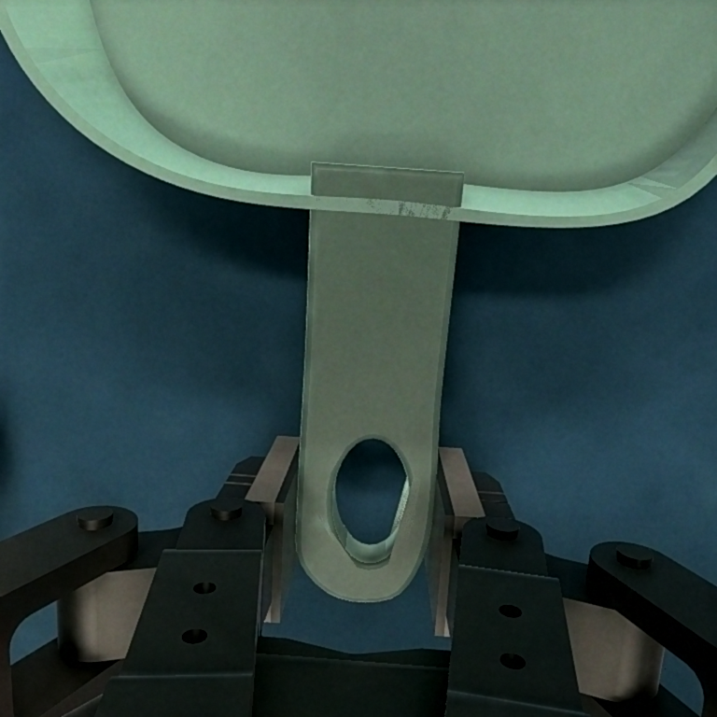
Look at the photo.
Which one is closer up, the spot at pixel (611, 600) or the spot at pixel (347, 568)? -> the spot at pixel (611, 600)
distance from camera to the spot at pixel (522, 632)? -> around 0.074 m
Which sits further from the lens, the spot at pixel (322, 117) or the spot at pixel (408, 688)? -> the spot at pixel (322, 117)
